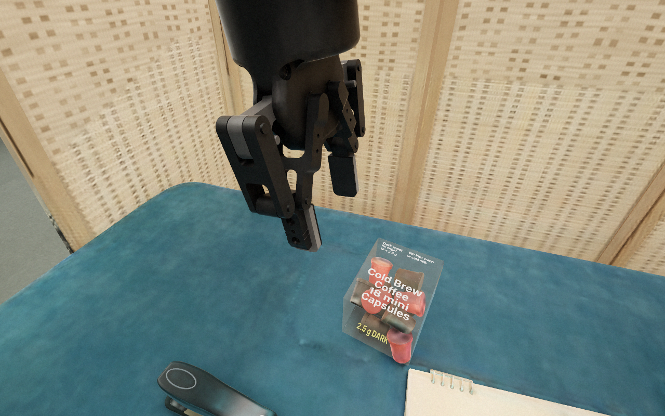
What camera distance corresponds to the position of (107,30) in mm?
501

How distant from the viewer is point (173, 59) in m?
0.636

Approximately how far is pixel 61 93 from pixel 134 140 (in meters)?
0.140

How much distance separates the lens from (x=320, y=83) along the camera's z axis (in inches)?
7.54

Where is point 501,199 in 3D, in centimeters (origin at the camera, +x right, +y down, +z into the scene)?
(40.6, -1.9, 75.4)

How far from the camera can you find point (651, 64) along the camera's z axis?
534 millimetres

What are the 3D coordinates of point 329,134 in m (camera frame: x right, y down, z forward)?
(-0.002, -0.049, 0.212)

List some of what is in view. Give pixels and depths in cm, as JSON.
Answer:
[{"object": "clear box", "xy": [380, 311], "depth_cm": 33.4}]

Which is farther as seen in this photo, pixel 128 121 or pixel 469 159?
pixel 469 159

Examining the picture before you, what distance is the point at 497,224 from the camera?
2.609ft

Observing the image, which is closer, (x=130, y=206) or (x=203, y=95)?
(x=130, y=206)

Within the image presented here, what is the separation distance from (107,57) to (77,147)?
0.156 metres

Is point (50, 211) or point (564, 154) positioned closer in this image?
point (50, 211)

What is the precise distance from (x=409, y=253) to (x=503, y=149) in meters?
0.438

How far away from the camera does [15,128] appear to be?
41.0 cm

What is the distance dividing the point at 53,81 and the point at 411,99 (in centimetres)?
61.8

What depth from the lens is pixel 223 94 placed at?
2.653 ft

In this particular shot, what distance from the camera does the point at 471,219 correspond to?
80.8 cm
